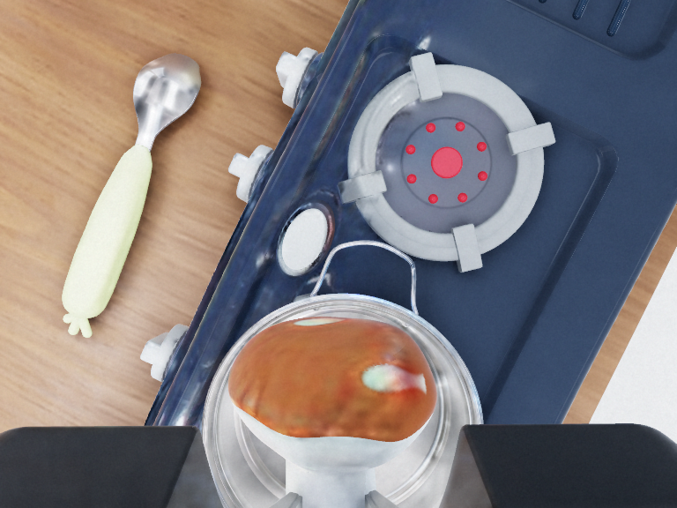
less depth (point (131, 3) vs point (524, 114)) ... point (524, 114)
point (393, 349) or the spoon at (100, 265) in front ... point (393, 349)
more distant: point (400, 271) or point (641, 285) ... point (641, 285)
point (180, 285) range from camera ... 27 cm
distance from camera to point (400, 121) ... 22 cm
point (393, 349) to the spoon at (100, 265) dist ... 18 cm
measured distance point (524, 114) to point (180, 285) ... 18 cm
